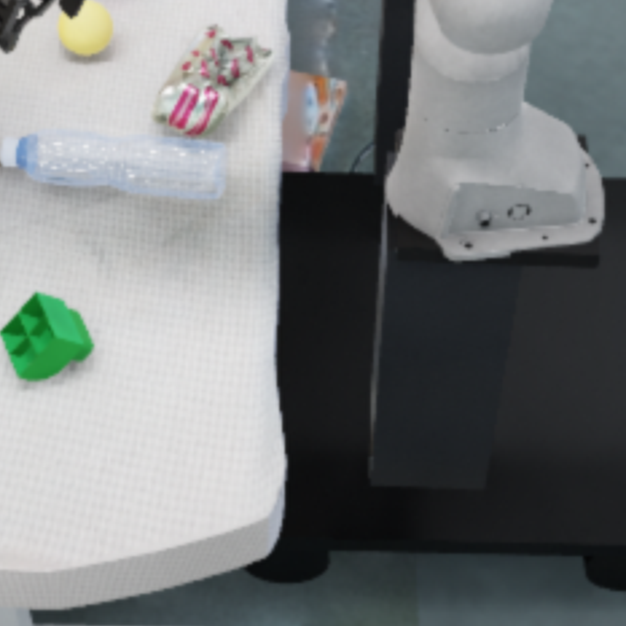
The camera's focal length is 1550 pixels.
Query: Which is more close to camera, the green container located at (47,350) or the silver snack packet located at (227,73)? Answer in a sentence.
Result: Between the green container located at (47,350) and the silver snack packet located at (227,73), the one more in the foreground is the green container.
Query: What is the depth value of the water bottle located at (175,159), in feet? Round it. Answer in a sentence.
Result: The water bottle located at (175,159) appears at a camera distance of 5 feet.
